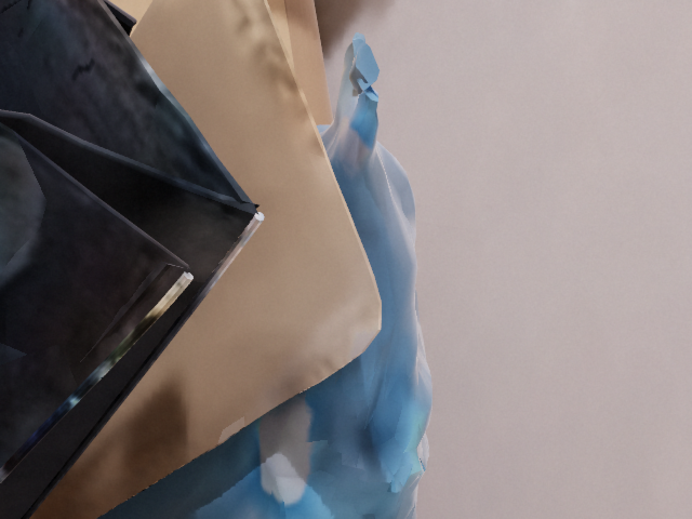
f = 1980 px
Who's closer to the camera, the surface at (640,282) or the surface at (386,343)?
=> I'd say the surface at (386,343).
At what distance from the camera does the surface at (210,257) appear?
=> Depth: 20.2 inches.
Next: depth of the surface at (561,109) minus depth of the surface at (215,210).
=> The surface at (561,109) sits 10.7 inches further back.
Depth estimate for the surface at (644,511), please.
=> The depth is 26.4 inches.
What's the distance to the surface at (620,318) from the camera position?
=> The camera is 27.8 inches from the surface at (620,318).
